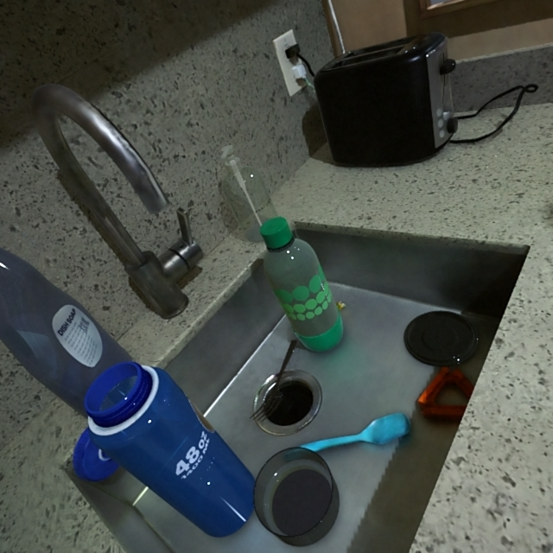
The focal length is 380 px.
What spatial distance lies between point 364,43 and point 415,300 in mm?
617

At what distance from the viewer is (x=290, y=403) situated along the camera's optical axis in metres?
0.65

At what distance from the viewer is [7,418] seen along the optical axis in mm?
532

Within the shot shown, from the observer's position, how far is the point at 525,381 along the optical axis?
1.165 feet

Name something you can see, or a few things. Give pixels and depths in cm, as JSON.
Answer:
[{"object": "green bottle", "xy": [301, 284], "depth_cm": 55.6}, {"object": "orange triangular stand", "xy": [428, 399], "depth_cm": 52.0}, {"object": "faucet", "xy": [155, 276], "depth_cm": 58.6}, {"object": "blue water bottle", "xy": [193, 479], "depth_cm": 40.6}, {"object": "glass bowl", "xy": [301, 483], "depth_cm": 49.5}, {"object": "clear soap bottle", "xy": [251, 187], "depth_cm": 64.4}]

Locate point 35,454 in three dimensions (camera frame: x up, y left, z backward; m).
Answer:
(-0.239, 0.322, -0.504)

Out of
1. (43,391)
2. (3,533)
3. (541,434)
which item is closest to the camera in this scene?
(541,434)

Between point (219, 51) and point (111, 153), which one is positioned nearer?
point (111, 153)

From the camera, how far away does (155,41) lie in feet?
1.96

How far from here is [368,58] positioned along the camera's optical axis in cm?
71.0

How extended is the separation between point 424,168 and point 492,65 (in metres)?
0.26

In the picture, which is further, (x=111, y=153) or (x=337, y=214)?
(x=337, y=214)

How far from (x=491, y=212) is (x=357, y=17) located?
58.4 cm

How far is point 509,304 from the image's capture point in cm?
42.4

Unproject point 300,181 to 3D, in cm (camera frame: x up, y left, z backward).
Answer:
(21.6, -5.4, -85.2)

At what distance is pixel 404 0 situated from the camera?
0.77 m

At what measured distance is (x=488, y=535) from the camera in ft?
0.92

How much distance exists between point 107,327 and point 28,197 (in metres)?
0.23
